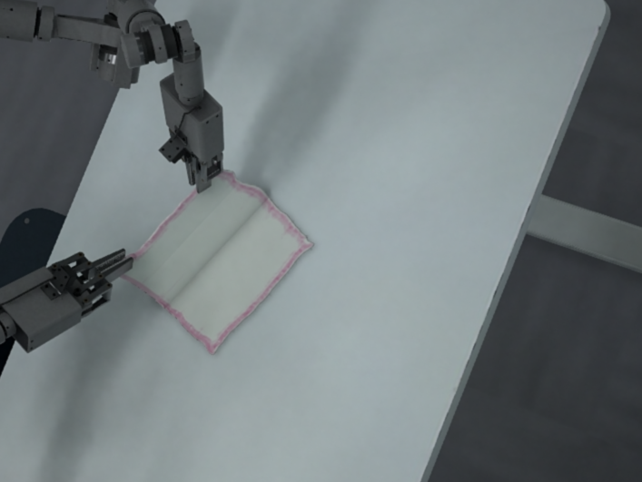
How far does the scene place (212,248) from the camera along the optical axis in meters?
3.296

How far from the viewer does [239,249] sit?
3.288m

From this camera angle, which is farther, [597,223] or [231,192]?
[597,223]

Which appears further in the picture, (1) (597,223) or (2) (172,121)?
(1) (597,223)

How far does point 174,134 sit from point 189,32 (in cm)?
23.0

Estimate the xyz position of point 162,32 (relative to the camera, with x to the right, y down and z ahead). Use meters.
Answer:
(-0.210, -0.278, 2.912)

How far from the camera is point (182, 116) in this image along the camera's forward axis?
305.1 cm

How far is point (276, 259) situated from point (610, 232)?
2.621ft

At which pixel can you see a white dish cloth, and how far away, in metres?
(227,250), 3.295 metres

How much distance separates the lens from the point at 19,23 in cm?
315.5

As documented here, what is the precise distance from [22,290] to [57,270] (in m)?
0.058

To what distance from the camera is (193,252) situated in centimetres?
328.7

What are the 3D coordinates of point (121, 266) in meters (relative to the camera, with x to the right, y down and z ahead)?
(-0.292, 0.037, 3.200)

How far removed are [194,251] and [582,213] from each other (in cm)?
85.8

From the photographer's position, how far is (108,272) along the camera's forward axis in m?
3.190

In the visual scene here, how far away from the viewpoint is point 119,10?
309.5 cm

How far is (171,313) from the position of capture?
3310mm

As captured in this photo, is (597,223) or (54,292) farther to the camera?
(597,223)
